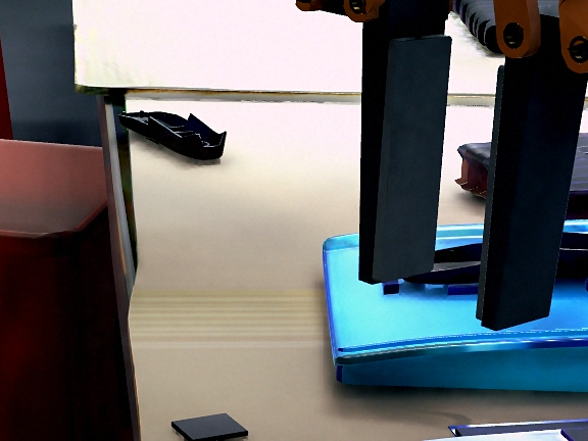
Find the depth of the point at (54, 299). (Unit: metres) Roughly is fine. I'd estimate 1.8 m.
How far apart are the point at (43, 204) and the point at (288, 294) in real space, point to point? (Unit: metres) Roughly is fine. I get 1.2 m.
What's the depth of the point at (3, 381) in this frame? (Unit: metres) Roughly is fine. 1.8 m.
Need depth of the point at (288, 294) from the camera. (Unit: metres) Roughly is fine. Its depth is about 0.7 m.
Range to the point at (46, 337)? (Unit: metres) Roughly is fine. It's 1.8 m away.
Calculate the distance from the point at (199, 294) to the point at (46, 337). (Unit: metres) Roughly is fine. It's about 1.1 m.
